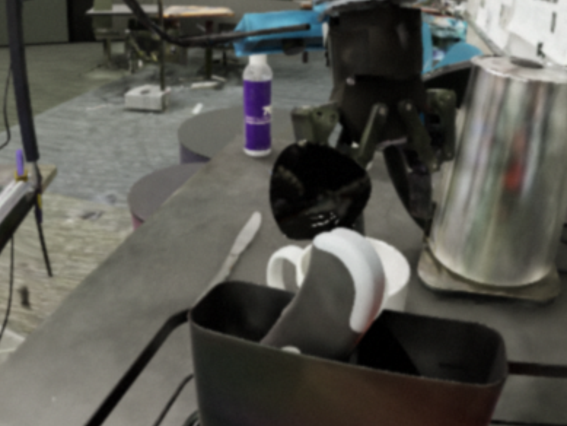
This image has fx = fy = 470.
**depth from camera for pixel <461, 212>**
~45.1 centimeters.

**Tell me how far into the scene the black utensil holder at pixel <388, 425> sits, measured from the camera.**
~20.6 centimeters.

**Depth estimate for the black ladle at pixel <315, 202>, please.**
~27.0 centimeters.

